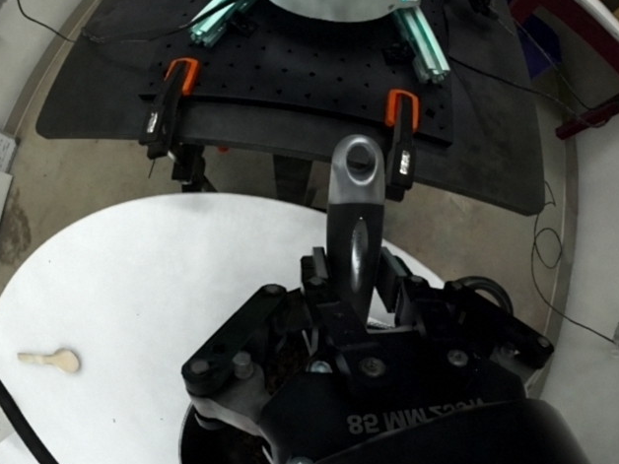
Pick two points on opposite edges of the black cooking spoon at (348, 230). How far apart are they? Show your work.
Real size ≈ 2.8 cm
Edges: (326, 229), (383, 233)
Size in the image = √((383 - 326)² + (233 - 229)²) = 57 px
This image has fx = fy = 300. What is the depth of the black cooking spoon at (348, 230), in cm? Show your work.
Depth = focal length · real size / size in the image = 300 · 2.8 / 57 = 14.7 cm
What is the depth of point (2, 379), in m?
0.286
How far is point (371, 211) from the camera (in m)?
0.139
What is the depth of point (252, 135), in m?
0.248
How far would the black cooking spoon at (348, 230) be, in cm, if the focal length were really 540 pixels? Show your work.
Depth = focal length · real size / size in the image = 540 · 2.8 / 57 = 26.5 cm
